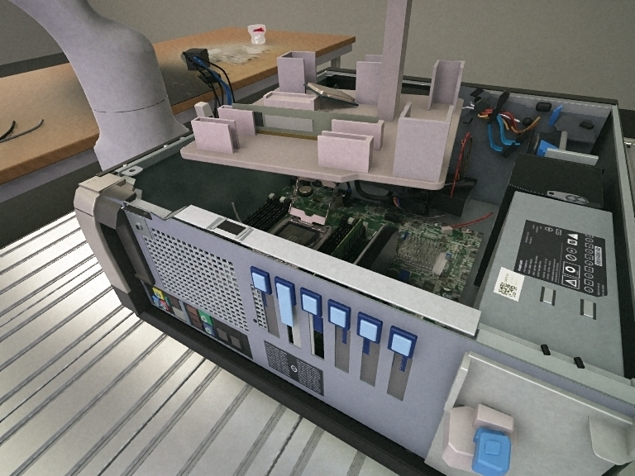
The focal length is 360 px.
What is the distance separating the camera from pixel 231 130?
291 millimetres

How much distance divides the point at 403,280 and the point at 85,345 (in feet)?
1.17

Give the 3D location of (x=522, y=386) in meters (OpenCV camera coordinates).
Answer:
(0.099, 0.071, 0.171)

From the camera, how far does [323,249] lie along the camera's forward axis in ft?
1.48

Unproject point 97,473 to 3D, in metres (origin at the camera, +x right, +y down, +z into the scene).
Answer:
(-0.180, 0.192, 0.291)

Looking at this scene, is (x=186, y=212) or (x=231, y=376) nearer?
(x=186, y=212)

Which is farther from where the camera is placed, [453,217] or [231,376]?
[453,217]

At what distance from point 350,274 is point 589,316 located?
136mm

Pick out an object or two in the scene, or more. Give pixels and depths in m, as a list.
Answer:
- silver cpu [317,88]: 0.366 m
- grey parts holder tray [397,147]: 0.242 m
- green memory stick [271,118]: 0.311 m

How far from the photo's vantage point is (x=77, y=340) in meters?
0.40

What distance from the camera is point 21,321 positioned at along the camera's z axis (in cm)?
41.6

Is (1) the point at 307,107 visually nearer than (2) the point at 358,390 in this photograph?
No

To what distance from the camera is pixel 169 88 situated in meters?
1.06

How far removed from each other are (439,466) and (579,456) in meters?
0.11

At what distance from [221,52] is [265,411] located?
147.4 centimetres

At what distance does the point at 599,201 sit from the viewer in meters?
0.29

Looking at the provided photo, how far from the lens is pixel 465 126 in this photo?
51.2cm

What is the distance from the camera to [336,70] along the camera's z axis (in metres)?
0.59
